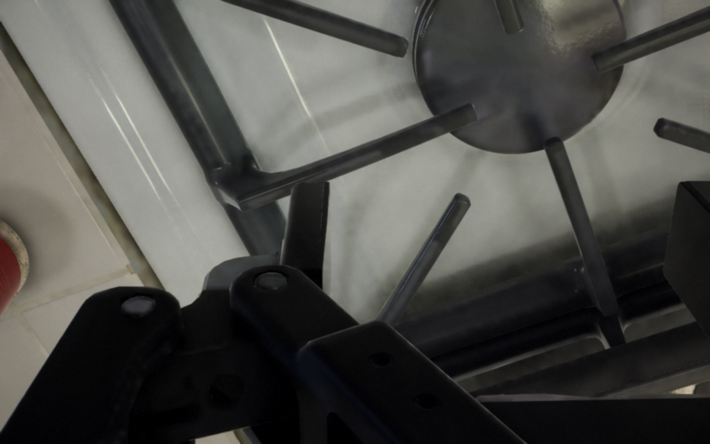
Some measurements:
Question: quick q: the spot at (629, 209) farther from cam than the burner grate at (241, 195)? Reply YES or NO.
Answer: YES

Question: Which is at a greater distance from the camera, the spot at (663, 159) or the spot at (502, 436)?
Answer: the spot at (663, 159)

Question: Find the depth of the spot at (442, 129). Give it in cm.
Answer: 30.7 cm

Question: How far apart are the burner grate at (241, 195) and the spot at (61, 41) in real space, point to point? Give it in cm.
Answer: 8.9 cm

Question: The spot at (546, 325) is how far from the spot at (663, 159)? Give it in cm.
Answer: 9.1 cm

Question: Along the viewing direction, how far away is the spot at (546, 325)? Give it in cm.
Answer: 37.7 cm

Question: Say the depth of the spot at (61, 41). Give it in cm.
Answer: 31.7 cm

